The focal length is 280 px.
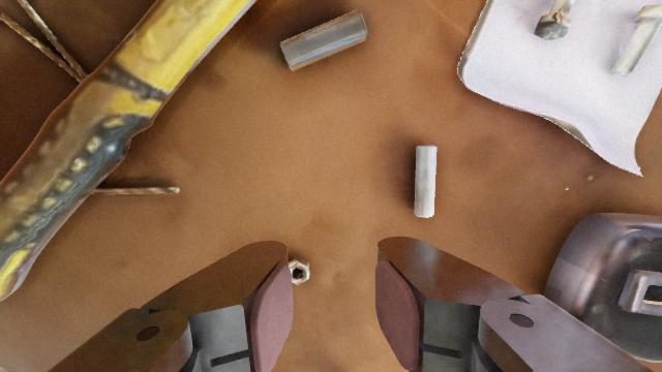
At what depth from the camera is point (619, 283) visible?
13.6 cm

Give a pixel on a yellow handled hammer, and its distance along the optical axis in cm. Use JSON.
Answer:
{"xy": [42, 189], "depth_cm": 13.3}

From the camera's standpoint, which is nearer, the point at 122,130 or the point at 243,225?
the point at 122,130

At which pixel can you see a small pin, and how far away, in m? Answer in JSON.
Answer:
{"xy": [426, 203], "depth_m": 0.148}

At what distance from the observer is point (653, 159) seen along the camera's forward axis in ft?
0.506

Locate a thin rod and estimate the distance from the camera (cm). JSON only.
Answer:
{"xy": [130, 192], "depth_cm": 15.5}

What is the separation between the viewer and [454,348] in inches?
3.12

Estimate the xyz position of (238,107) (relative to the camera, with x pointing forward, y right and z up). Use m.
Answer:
(0.150, -0.050, 0.042)

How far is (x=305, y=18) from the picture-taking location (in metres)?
0.141

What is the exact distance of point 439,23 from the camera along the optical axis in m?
0.141

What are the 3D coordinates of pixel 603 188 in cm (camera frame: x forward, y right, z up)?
(15.7, 15.5, -0.1)

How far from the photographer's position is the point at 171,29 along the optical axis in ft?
0.398

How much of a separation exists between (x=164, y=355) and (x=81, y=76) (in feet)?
0.515

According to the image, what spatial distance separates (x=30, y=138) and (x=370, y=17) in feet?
0.645

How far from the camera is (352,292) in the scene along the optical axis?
0.170 m

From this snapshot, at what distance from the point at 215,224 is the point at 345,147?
8.9cm

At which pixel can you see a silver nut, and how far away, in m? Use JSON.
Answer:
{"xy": [304, 274], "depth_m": 0.160}

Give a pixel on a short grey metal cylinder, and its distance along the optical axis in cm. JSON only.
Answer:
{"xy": [337, 32], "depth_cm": 13.1}

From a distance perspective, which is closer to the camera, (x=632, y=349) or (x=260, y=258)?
(x=260, y=258)

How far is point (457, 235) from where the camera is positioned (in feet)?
0.535

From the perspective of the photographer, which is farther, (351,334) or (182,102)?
(351,334)

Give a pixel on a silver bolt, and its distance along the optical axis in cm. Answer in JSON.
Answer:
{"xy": [559, 25], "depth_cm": 12.8}

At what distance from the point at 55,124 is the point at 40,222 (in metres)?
0.053
